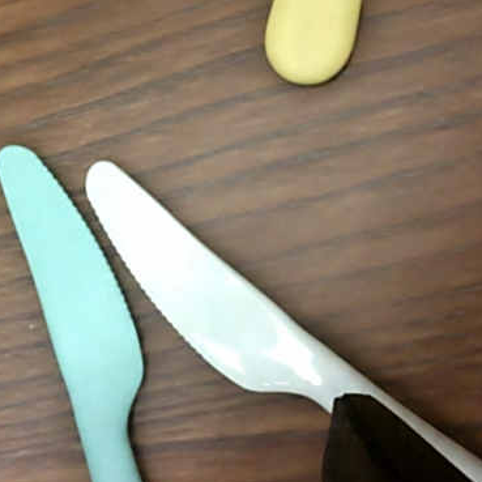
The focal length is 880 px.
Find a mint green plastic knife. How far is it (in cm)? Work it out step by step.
Position in the image: (103, 358)
Endpoints: (52, 342), (130, 318)
Apparent size = sqrt((130 - 52)^2 + (342 - 318)^2) = 82 px
Physical size: about 2.2 cm
Distance = focal length * physical size / apparent size = 880 * 2.2 / 82 = 23.6 cm
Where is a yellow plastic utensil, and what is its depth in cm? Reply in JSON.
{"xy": [323, 11], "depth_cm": 22.2}
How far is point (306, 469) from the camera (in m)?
0.221
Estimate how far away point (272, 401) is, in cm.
22.4
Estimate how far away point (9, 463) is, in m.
0.237
